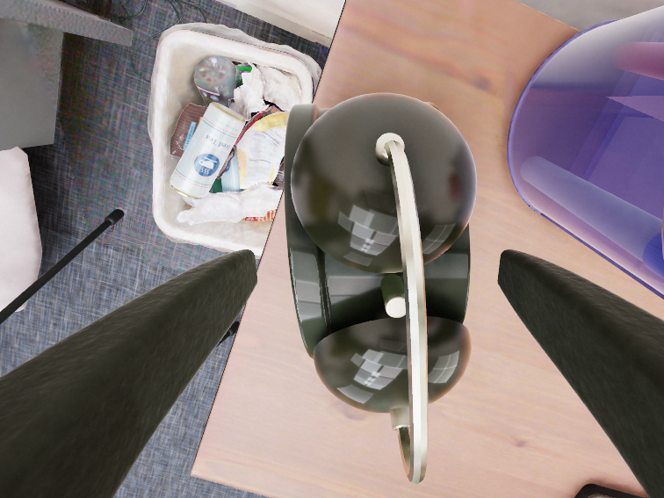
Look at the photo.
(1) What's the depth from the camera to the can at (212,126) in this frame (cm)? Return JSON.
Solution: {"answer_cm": 50.5}
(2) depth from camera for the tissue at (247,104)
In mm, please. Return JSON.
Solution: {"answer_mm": 548}
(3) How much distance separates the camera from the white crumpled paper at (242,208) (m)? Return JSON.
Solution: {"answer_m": 0.599}
